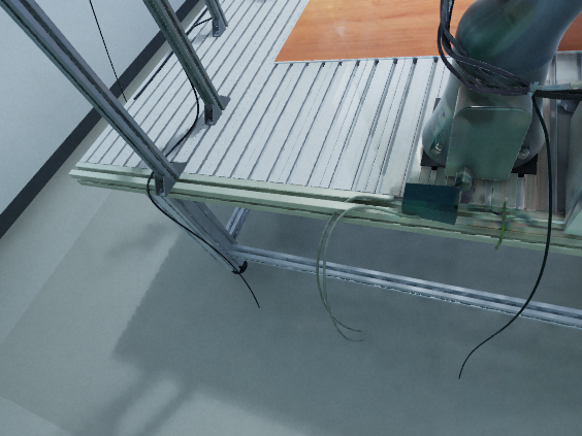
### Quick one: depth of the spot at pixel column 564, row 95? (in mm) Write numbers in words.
three hundred seventy-one millimetres

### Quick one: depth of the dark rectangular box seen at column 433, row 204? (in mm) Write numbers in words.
five hundred thirteen millimetres

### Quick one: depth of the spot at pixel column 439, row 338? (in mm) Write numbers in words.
one thousand ninety-three millimetres

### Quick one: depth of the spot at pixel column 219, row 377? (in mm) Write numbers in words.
one thousand two hundred forty-one millimetres

